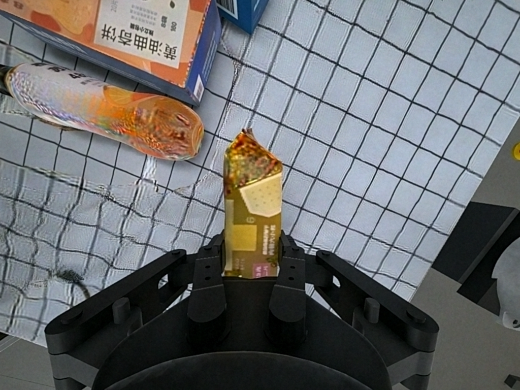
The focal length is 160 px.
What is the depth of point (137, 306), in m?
0.074
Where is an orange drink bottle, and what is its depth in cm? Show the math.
Pixel: (44, 92)
Endpoints: (95, 132), (111, 84)
Size in pixels = sqrt((111 - 95)**2 + (132 - 84)**2) = 51 px
Physical size ~ 5.2 cm
Distance = focal length * physical size / size in pixels = 160 * 5.2 / 51 = 16.3 cm
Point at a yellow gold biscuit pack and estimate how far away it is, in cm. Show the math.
Pixel: (256, 198)
Endpoints: (224, 203), (281, 203)
Size in pixels = 281 - 224 = 57 px
Physical size ~ 4.4 cm
Distance = focal length * physical size / size in pixels = 160 * 4.4 / 57 = 12.4 cm
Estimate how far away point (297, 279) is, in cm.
7.1
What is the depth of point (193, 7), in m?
0.155
